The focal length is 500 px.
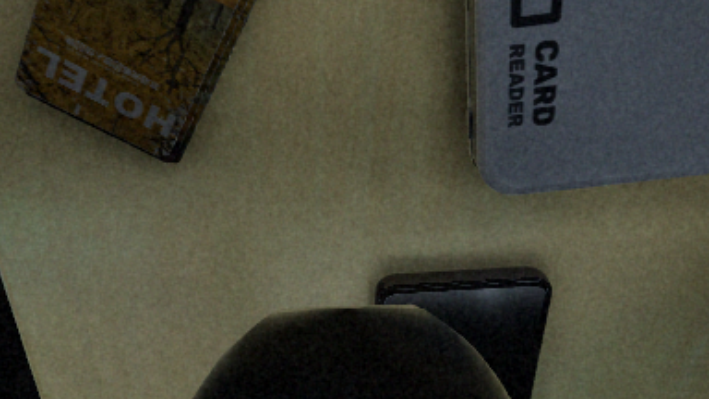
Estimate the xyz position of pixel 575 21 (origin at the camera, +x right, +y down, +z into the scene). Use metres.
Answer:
(0.062, -0.050, 0.138)

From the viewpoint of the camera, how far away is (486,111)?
0.497 ft

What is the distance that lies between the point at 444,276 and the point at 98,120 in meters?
0.14

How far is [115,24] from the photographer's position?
154 millimetres

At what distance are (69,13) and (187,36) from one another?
0.120 feet

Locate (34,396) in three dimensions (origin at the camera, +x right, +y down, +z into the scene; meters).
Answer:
(-0.271, 0.166, 0.423)

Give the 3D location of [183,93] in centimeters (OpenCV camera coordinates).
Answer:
(-5.7, -3.6, 16.5)

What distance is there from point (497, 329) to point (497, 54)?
0.388ft

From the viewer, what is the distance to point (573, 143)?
15.5 cm

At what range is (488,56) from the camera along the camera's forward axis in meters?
0.14

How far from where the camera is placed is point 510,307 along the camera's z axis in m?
0.20

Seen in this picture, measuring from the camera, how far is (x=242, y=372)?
2.56 inches

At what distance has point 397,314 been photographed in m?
0.07

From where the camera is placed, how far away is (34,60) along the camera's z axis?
159 mm

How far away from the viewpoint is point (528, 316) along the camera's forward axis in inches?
8.10
